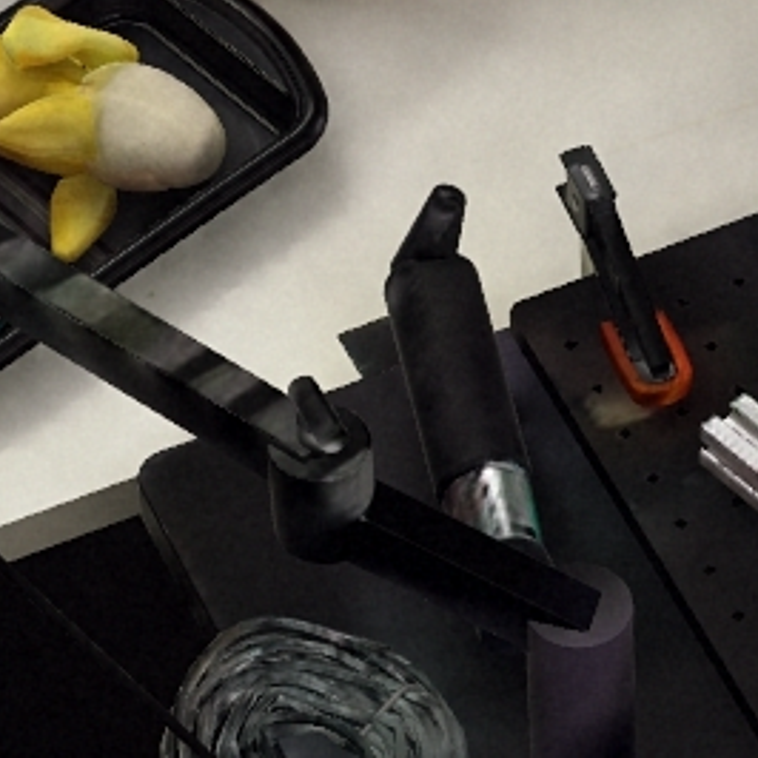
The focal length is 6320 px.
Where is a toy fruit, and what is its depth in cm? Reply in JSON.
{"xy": [32, 75], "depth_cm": 272.4}
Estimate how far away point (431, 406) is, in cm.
252.8
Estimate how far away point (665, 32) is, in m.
2.787
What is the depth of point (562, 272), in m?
2.701
